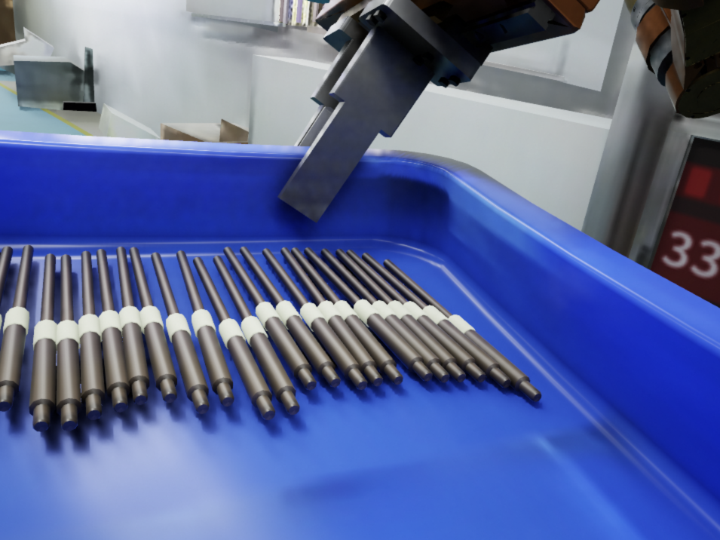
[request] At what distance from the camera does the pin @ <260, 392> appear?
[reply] 130 millimetres
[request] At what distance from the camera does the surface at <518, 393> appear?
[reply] 152 millimetres
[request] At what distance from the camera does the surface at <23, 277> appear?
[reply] 170 millimetres
